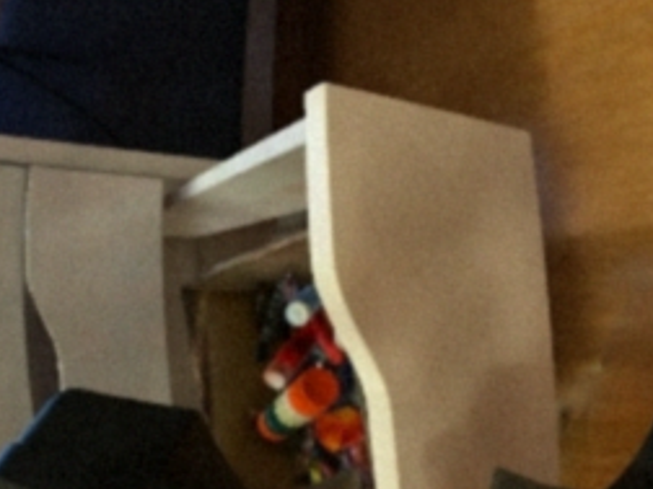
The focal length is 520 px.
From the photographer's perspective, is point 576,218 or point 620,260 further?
point 576,218

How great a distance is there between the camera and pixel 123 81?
1079mm

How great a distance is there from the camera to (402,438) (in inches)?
7.97

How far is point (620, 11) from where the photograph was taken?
0.516 m

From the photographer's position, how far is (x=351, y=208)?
20.0cm

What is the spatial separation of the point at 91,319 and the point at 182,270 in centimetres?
35.6

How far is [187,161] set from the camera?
0.397 m

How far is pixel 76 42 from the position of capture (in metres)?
1.016

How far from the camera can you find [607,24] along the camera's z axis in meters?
0.534

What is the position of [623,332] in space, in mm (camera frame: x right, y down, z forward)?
(343, 115, 535)

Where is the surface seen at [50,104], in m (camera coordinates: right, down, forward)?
(-0.605, -0.270, 0.985)

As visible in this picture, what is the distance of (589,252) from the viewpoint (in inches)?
22.60

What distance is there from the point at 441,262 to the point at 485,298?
0.034 meters

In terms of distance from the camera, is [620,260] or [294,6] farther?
[294,6]

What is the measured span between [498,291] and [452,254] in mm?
37

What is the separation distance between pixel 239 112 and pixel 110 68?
34.1 cm

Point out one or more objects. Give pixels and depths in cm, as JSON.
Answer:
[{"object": "desk drawer", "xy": [110, 228], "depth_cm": 35.3}]

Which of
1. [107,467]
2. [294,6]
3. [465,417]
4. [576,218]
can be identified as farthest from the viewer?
[294,6]
